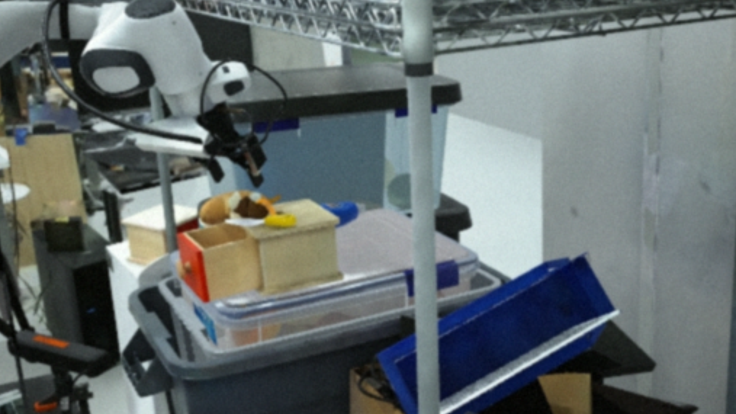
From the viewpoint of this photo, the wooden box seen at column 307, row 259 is 5.2 ft away.
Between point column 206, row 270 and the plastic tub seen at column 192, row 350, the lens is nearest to point column 206, row 270.
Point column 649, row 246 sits 7.7 ft from the camera.
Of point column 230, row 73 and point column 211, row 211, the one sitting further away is point column 211, row 211.
